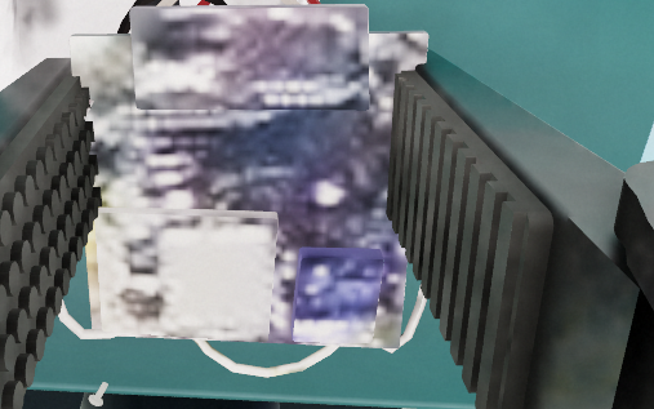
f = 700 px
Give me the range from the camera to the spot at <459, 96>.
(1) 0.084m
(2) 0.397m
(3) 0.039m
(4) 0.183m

1

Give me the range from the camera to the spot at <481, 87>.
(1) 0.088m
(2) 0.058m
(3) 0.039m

1

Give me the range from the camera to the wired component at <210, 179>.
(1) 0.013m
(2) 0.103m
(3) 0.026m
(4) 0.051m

2

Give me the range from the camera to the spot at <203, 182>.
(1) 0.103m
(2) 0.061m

1

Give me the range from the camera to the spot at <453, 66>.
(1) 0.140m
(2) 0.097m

2

